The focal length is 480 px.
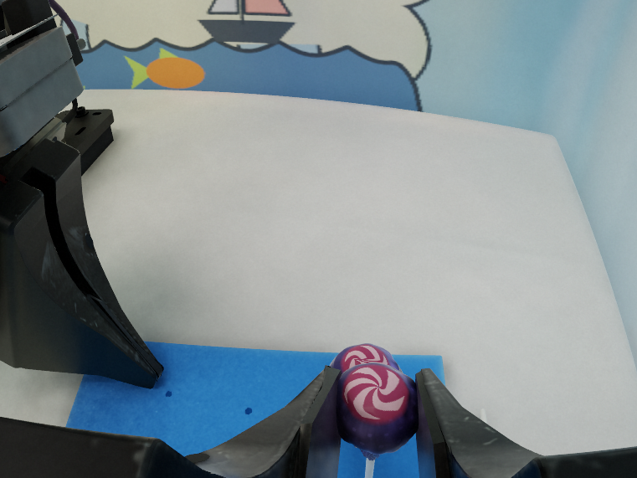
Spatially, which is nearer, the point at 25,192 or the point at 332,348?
the point at 25,192

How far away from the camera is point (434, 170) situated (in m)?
0.408

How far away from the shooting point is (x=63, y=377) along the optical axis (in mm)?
246

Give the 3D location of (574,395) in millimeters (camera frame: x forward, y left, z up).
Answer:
(233, -142, -88)

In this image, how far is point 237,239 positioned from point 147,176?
0.407ft

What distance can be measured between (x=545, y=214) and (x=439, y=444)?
13.01 inches

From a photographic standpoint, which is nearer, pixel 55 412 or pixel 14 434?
pixel 14 434

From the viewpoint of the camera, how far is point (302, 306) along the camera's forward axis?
288 mm

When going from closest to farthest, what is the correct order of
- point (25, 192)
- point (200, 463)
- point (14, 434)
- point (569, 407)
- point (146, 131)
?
1. point (14, 434)
2. point (200, 463)
3. point (25, 192)
4. point (569, 407)
5. point (146, 131)

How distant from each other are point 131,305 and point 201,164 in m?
0.163

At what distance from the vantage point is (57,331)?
0.187 metres

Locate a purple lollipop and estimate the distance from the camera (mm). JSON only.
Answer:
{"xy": [385, 398], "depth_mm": 125}

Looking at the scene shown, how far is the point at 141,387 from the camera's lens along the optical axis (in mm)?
229

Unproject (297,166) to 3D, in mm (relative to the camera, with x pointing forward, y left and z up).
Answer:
(409, 18, 62)

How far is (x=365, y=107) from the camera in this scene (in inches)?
19.80

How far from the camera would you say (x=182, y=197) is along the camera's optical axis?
37.5 cm

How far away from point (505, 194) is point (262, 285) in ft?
0.716

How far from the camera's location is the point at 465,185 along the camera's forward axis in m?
0.392
